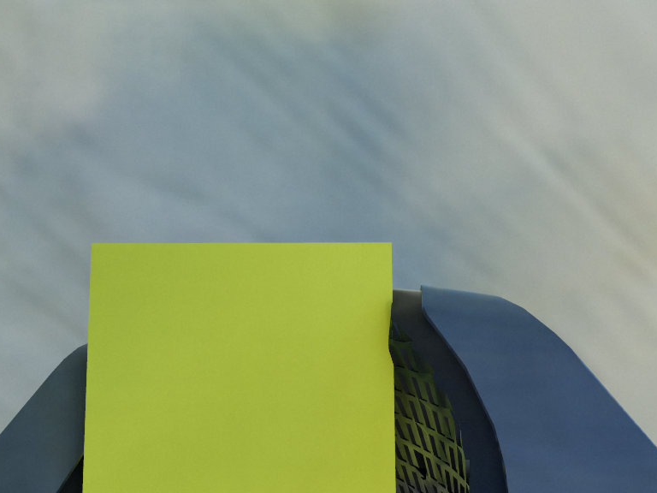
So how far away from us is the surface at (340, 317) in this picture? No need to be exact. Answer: 3 inches
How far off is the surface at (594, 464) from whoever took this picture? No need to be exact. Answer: 3 inches
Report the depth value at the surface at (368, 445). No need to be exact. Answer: 3 inches
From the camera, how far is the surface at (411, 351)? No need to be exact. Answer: 3 inches
